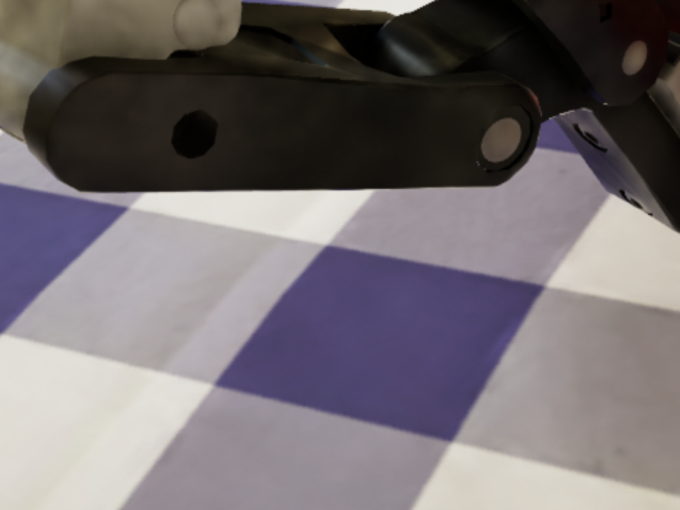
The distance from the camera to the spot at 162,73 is 167 mm.
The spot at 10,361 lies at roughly 315 mm from the camera.
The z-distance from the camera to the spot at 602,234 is 320 mm.
